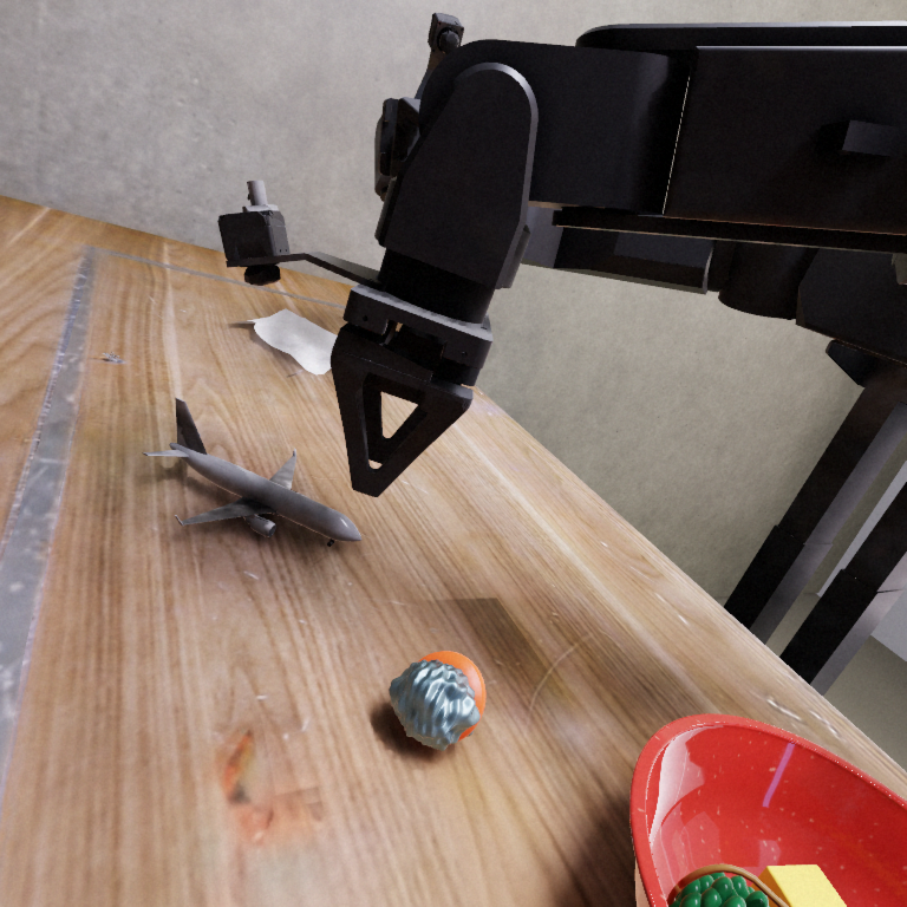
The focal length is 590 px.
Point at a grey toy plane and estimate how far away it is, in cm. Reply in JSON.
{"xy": [265, 496], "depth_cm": 36.4}
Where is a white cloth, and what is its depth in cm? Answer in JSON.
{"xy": [298, 340], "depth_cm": 72.8}
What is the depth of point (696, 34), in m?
0.229
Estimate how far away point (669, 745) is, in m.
0.234
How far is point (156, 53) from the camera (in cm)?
92.5
